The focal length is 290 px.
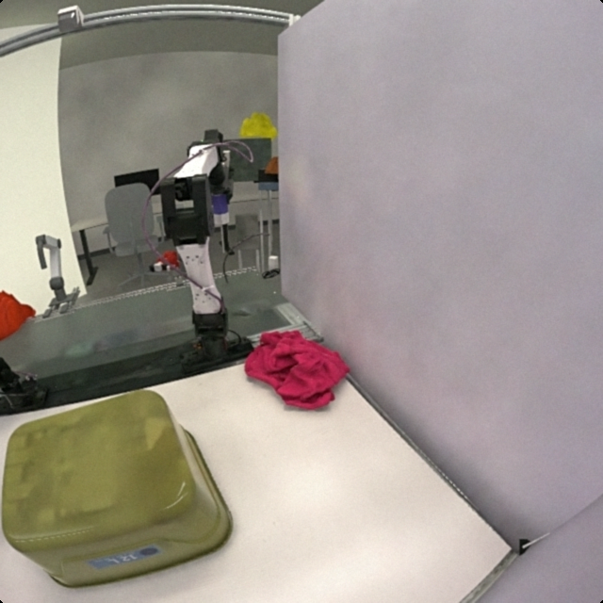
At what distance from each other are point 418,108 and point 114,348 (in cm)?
95.4

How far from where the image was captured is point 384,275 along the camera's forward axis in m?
0.550

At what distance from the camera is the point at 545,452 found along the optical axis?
0.275 metres

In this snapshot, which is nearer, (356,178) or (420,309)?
(420,309)

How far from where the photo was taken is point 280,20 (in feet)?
1.946

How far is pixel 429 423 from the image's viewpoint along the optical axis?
0.506 metres

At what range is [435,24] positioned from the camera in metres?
0.262

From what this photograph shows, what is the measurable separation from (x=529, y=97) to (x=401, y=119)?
0.745ft

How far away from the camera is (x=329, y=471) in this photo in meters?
0.474

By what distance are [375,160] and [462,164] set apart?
0.627 feet

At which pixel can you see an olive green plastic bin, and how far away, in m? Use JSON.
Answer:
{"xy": [79, 502], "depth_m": 0.236}

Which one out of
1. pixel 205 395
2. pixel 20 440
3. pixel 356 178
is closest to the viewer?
pixel 20 440

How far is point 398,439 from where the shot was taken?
0.532 meters

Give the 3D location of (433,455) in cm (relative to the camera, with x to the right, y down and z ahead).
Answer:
(27.2, 31.7, 50.2)

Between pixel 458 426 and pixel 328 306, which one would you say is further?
pixel 328 306

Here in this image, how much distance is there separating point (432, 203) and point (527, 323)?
0.225 m

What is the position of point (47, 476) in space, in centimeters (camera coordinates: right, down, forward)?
(-36.4, 25.0, 25.1)

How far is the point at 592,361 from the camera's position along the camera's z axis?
0.705 feet
